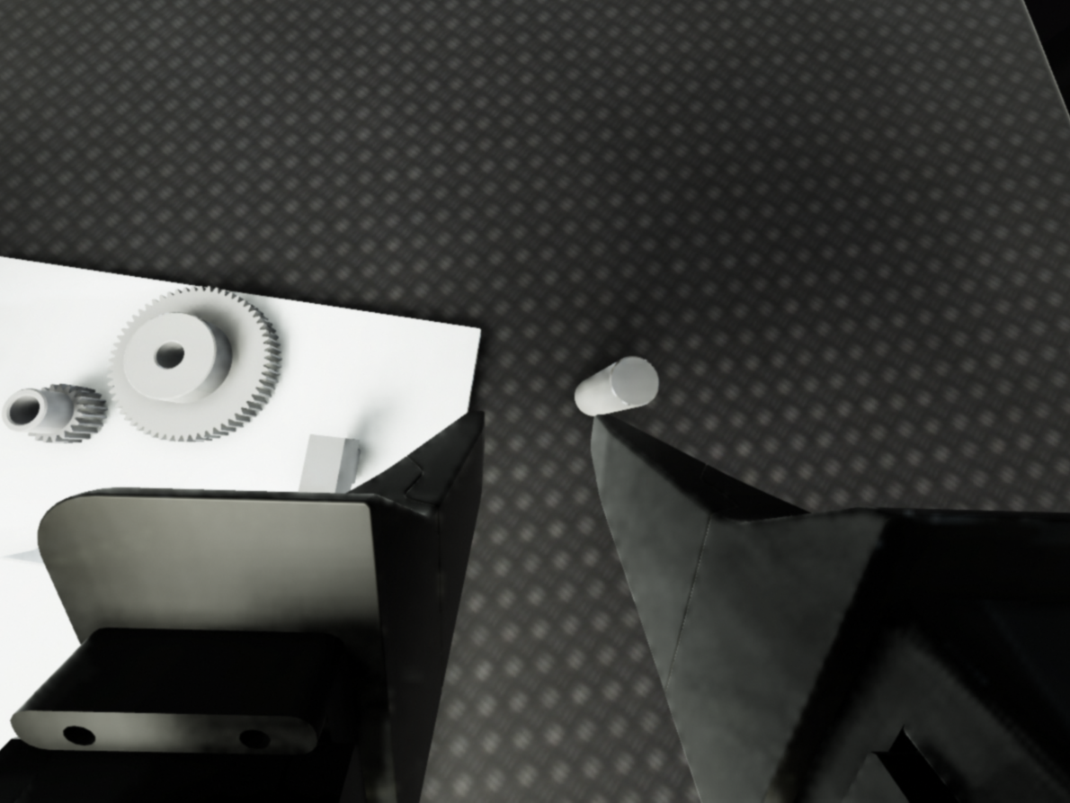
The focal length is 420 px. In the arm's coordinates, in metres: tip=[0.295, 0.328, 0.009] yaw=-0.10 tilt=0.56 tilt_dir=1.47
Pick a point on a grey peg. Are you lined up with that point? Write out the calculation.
Grey peg: pixel (596, 393)
Where the gripper would land: (521, 441)
Error right in the image ≈ 0.023 m
Error up in the image ≈ 0.016 m
Image right, in the arm's axes = (cos(yaw), sin(yaw)) = (cos(-0.10), sin(-0.10)) = (0.995, -0.100)
Image up, in the arm's axes = (-sin(yaw), cos(yaw)) = (0.100, 0.995)
Move = error right × image right + error up × image up = 0.023 × (0.995, -0.100) + 0.016 × (0.100, 0.995) = (0.024, 0.014) m
Goal = tip + move = (0.295, 0.328) + (0.024, 0.014) = (0.319, 0.342) m
Length of the move = √(0.024² + 0.014²) = 0.028 m
Lined up (within 0.02 m)? 0.028 ≥ 0.02, so no
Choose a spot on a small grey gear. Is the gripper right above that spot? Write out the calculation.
Small grey gear: pixel (49, 408)
Where the gripper would land: (521, 441)
Error right in the image ≈ -0.171 m
Error up in the image ≈ 0.006 m
Image right, in the arm's axes = (cos(yaw), sin(yaw)) = (cos(-0.10), sin(-0.10)) = (0.995, -0.100)
Image up, in the arm's axes = (-sin(yaw), cos(yaw)) = (0.100, 0.995)
Move = error right × image right + error up × image up = -0.171 × (0.995, -0.100) + 0.006 × (0.100, 0.995) = (-0.170, 0.023) m
Goal = tip + move = (0.295, 0.328) + (-0.170, 0.023) = (0.125, 0.351) m
Length of the move = √((-0.170)² + 0.023²) = 0.172 m
Lined up (within 0.02 m)? 0.172 ≥ 0.02, so no
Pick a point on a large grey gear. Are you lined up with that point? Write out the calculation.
Large grey gear: pixel (191, 395)
Where the gripper would land: (521, 441)
Error right in the image ≈ -0.124 m
Error up in the image ≈ 0.013 m
Image right, in the arm's axes = (cos(yaw), sin(yaw)) = (cos(-0.10), sin(-0.10)) = (0.995, -0.100)
Image up, in the arm's axes = (-sin(yaw), cos(yaw)) = (0.100, 0.995)
Move = error right × image right + error up × image up = -0.124 × (0.995, -0.100) + 0.013 × (0.100, 0.995) = (-0.122, 0.025) m
Goal = tip + move = (0.295, 0.328) + (-0.122, 0.025) = (0.173, 0.353) m
Length of the move = √((-0.122)² + 0.025²) = 0.125 m
Lined up (within 0.02 m)? 0.125 ≥ 0.02, so no
